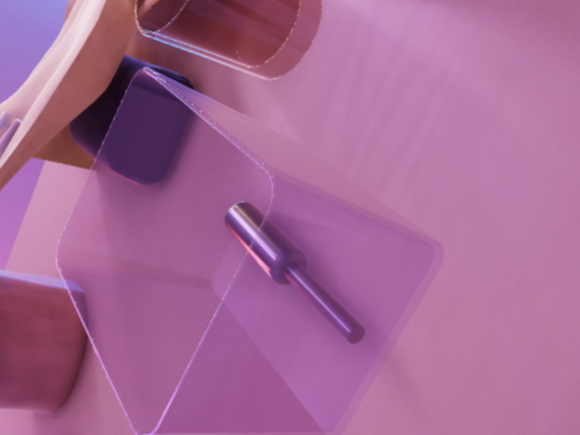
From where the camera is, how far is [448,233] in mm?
258

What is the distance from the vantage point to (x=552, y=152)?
234 millimetres

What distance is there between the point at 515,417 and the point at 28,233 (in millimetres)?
474

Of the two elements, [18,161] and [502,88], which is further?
[18,161]

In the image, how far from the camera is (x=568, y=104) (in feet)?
0.77

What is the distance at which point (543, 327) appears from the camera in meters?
0.22

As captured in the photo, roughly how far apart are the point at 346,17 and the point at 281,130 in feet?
0.21

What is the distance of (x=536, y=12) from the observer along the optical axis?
25.1 centimetres

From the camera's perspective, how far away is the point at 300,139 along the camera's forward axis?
33.6 centimetres

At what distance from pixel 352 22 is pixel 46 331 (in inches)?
10.79

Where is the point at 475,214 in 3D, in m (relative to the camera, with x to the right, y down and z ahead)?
(0.066, -0.001, 0.251)

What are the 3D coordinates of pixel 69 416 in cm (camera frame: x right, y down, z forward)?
(-14.6, 13.1, 44.9)

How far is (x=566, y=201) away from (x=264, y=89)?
18.7 cm

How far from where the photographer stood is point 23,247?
1.939ft

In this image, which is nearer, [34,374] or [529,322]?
[529,322]

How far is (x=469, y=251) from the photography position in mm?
249

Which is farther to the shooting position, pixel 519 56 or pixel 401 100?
pixel 401 100
